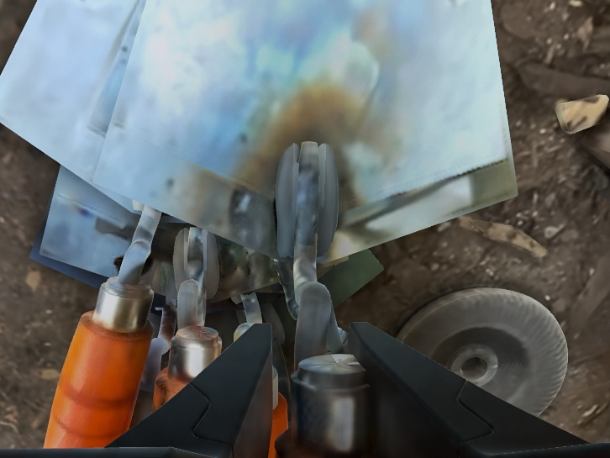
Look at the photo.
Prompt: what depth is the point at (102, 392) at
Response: ~14.3 cm.

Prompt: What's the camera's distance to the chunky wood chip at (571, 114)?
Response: ~22.5 cm.

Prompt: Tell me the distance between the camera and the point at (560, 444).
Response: ~5.6 cm.

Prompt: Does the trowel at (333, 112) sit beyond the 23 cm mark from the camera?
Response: No.

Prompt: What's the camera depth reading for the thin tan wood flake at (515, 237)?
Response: ~24.3 cm.

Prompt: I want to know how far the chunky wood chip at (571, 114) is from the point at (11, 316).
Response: ~28.9 cm.

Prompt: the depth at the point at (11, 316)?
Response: ~23.2 cm.

